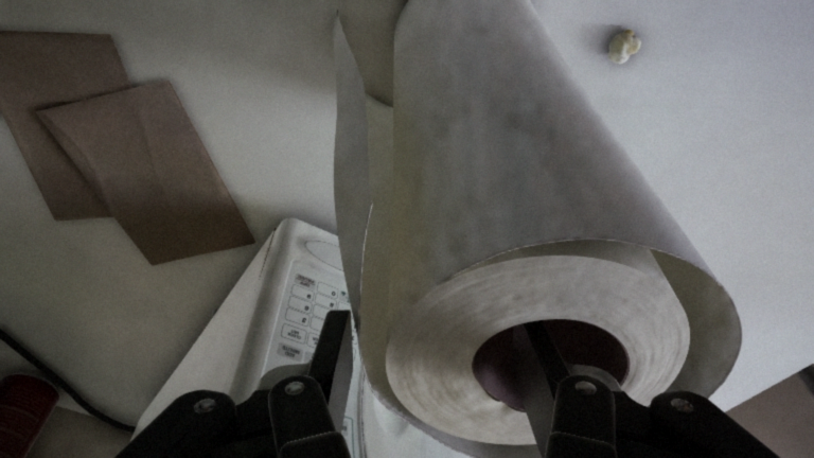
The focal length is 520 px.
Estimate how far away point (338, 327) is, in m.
0.15
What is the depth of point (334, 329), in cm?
14.7
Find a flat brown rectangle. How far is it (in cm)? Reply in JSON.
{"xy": [162, 190], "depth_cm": 44.3}
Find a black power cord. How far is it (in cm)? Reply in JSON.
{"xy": [130, 428], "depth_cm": 66.0}
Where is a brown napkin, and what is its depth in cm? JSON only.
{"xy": [38, 73], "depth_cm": 38.1}
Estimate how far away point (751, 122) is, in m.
0.41
